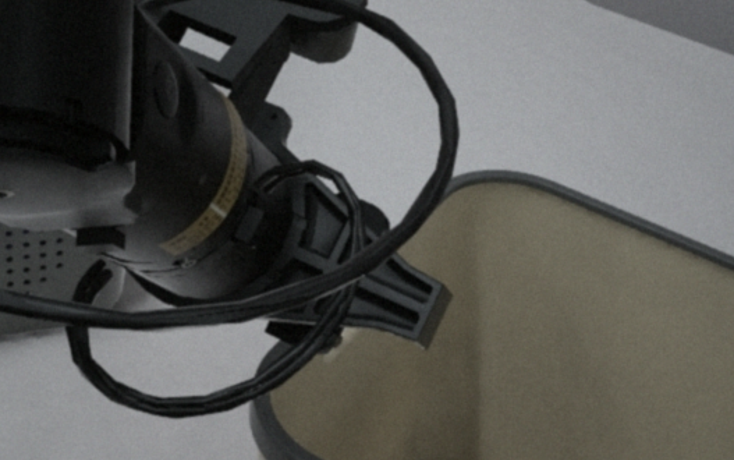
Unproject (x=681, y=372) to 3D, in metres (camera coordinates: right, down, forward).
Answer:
(0.166, 0.075, 0.661)

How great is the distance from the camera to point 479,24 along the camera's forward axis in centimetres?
125.5

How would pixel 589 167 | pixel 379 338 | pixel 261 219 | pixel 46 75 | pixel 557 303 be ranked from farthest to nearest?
pixel 589 167, pixel 557 303, pixel 379 338, pixel 261 219, pixel 46 75

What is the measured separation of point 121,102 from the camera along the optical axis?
0.871ft

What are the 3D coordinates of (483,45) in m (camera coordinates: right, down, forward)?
(0.115, -0.181, 1.220)

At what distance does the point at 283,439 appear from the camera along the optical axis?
480 millimetres

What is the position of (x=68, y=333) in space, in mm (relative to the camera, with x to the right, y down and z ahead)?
(-79, 27, 326)

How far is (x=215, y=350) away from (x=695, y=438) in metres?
0.316

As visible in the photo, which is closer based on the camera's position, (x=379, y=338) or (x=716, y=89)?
(x=379, y=338)

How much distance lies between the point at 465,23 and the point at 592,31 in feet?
0.441

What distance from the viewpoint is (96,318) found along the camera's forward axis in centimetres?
20.9

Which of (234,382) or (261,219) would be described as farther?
(234,382)

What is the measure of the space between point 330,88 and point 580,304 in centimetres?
49.1

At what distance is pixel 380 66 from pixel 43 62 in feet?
3.021

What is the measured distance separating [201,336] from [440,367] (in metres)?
0.189

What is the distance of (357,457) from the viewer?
66.6 centimetres

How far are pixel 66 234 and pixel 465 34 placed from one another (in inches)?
23.06

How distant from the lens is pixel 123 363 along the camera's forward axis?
0.799 meters

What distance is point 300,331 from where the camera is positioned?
1.353 ft

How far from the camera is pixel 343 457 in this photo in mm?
645

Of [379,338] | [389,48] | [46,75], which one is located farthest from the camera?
[389,48]

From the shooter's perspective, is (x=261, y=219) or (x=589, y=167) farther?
(x=589, y=167)

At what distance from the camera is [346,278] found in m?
0.226
